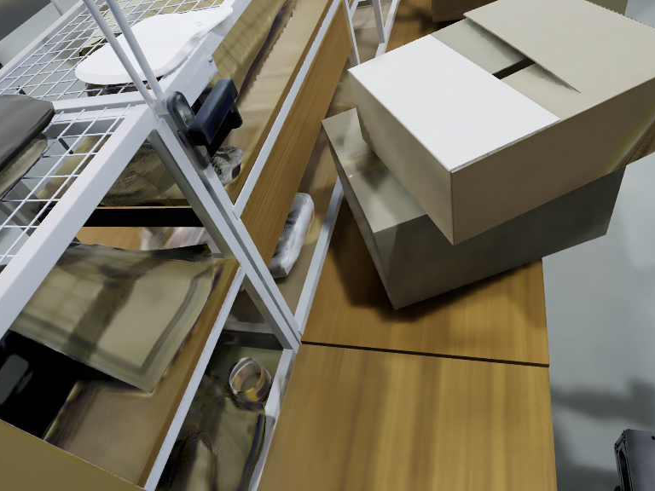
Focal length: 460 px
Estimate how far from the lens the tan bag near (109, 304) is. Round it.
Somewhere near 65 centimetres.

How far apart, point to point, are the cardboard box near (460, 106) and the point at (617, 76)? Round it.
Estimated: 24 centimetres.

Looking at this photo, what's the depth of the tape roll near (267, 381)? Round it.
It's about 97 centimetres away.

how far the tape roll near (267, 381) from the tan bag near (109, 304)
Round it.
I'd say 42 centimetres.

